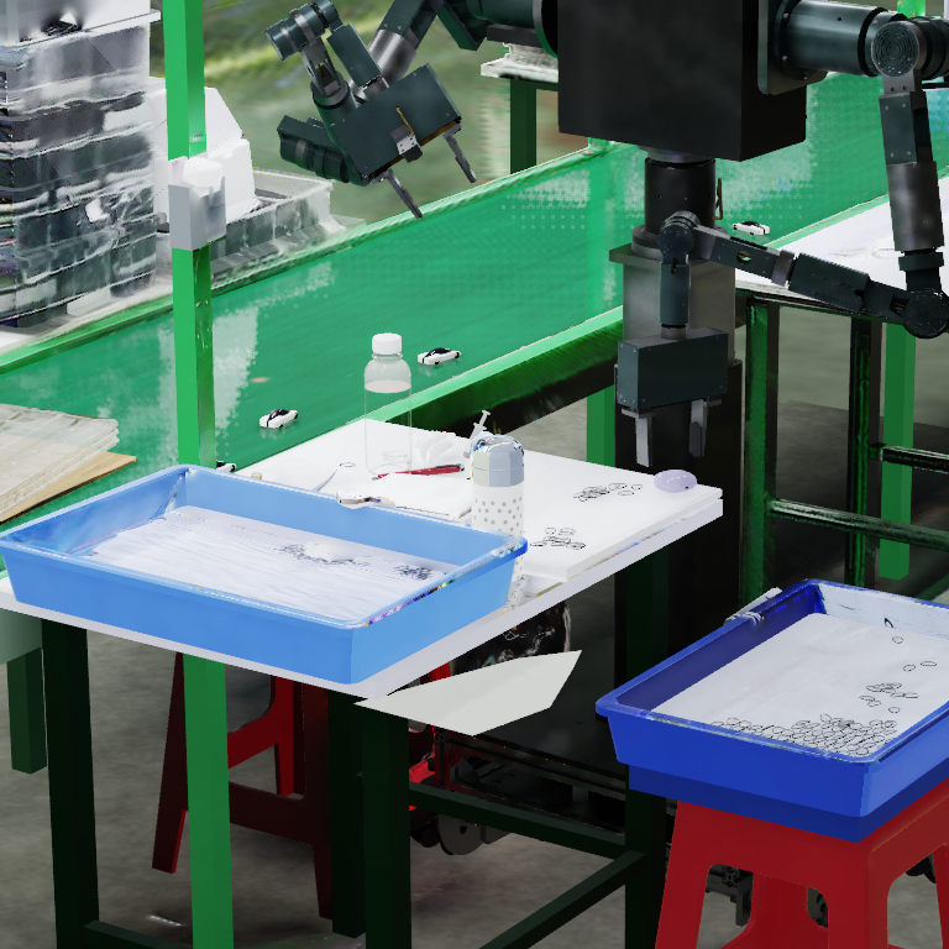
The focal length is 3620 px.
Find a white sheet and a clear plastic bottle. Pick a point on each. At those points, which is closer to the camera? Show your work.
White sheet: pixel (447, 704), depth ≈ 423.6 cm
Clear plastic bottle: pixel (397, 393), depth ≈ 482.8 cm
Compare the depths: 423.6 < 482.8
Closer to the camera: white sheet
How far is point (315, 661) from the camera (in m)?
4.184
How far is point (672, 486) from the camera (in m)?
4.770
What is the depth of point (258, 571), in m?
4.442
